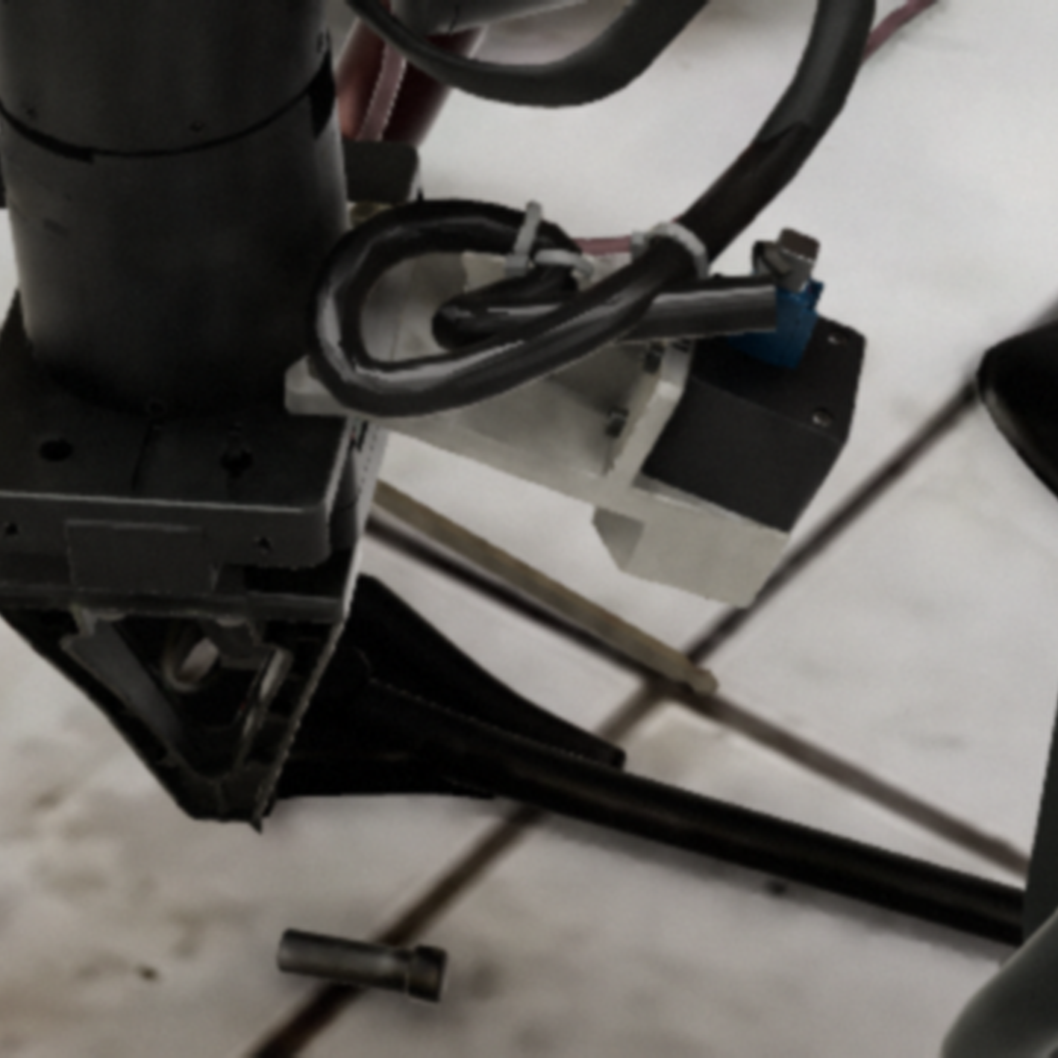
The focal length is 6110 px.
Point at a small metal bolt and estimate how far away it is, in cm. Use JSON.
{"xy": [362, 968], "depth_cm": 114.4}
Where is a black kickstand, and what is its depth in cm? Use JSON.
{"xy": [459, 718], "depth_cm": 118.5}
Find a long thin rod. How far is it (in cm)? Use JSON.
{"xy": [551, 589], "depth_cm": 122.7}
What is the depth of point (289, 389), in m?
1.022
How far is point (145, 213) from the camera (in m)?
0.998
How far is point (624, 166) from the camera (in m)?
1.338
